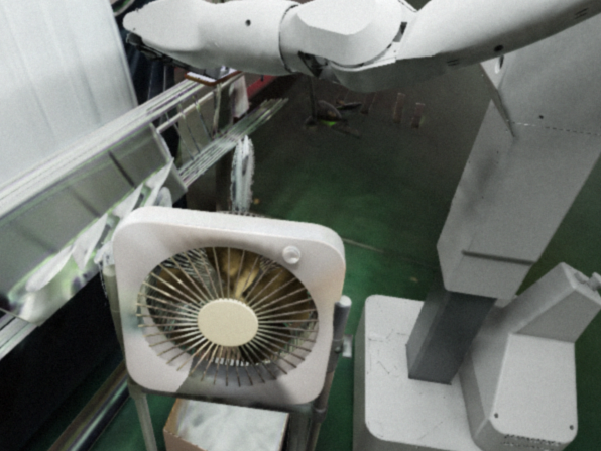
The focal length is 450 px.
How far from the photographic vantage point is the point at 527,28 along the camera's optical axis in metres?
0.489

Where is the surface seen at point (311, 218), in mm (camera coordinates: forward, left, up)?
(2191, -52, 34)

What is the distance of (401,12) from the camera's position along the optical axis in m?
0.543

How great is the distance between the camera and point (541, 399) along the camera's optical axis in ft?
3.534

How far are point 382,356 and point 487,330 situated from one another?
0.992 ft

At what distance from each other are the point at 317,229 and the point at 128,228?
0.294m

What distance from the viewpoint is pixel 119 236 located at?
70.1 cm

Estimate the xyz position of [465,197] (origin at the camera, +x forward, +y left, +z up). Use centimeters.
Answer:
(96.6, -35.7, 6.1)

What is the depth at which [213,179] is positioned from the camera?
2.372 metres

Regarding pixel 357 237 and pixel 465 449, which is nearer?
pixel 465 449

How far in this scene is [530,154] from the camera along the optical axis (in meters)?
0.775

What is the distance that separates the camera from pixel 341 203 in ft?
7.609

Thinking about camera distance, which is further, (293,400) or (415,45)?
(293,400)

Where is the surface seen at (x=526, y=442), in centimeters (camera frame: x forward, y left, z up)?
(106.1, -54.2, -51.9)

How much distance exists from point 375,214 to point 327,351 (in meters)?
1.531

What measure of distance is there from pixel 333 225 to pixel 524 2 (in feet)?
5.618

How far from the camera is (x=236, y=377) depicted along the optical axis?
88.3cm

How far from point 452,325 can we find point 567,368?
304 millimetres

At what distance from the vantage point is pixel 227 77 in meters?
1.013

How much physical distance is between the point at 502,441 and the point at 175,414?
0.798 m

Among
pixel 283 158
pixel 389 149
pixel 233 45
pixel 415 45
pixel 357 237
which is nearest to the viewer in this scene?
pixel 415 45

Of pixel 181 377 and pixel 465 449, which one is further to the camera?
pixel 465 449

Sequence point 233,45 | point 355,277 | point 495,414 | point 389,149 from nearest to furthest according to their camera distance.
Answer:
point 233,45, point 495,414, point 355,277, point 389,149
